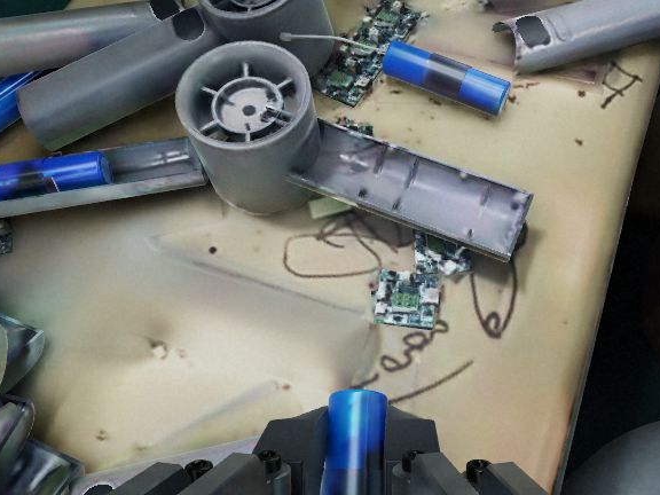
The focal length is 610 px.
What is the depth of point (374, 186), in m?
0.27
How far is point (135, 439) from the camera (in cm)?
24.1
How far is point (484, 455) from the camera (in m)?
0.24
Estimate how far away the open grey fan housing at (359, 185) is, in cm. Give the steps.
Real span ≈ 13.8 cm
Endpoints: (178, 80), (467, 248)
Span in pixels = √((467 − 178)² + (248 − 80)²) = 334 px
Distance from the camera = focal length × real span ÷ span in pixels = 610 × 13.8 ÷ 334 = 25.2 cm
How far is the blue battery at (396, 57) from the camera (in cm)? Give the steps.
Real span ≈ 1.8 cm
Endpoints: (390, 76), (402, 42)
Span in pixels = √((402 − 390)² + (76 − 42)²) = 36 px
Distance from the camera = focal length × real span ÷ span in pixels = 610 × 1.8 ÷ 36 = 30.5 cm
